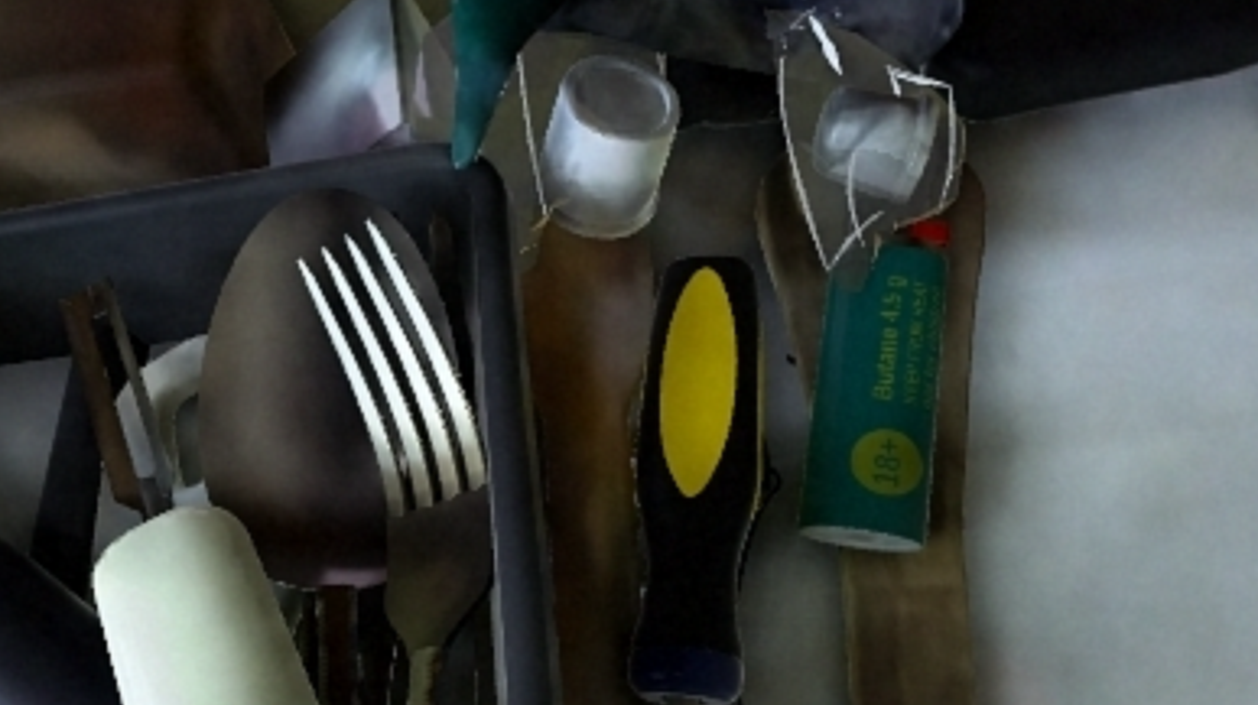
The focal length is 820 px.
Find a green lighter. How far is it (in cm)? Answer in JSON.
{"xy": [889, 355], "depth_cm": 17.3}
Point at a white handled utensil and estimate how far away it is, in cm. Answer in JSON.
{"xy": [235, 687], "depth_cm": 13.2}
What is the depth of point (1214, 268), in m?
0.194
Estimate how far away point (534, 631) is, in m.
0.129
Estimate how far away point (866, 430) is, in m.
0.168
